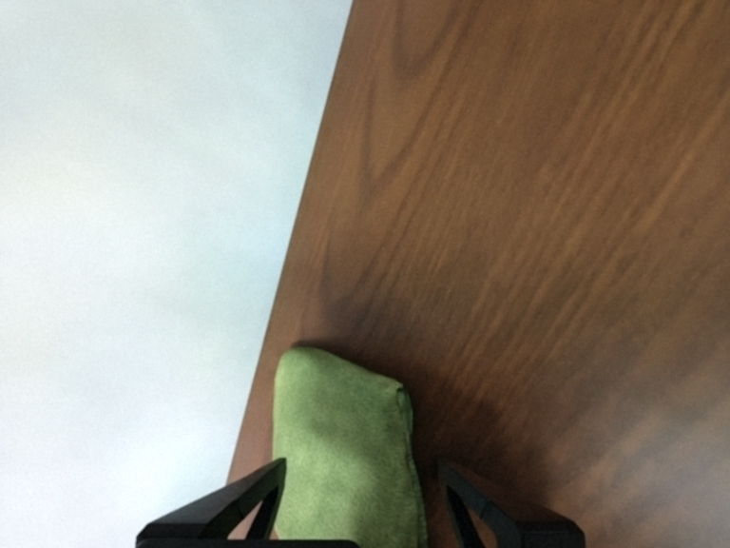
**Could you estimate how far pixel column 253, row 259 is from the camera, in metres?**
0.263 m.

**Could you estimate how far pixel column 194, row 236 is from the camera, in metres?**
0.217 m.

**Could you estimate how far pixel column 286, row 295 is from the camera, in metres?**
0.278 m.

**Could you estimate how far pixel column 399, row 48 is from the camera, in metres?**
0.188 m.

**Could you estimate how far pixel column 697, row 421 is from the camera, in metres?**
0.087 m.

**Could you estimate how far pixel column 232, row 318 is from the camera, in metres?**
0.272 m.

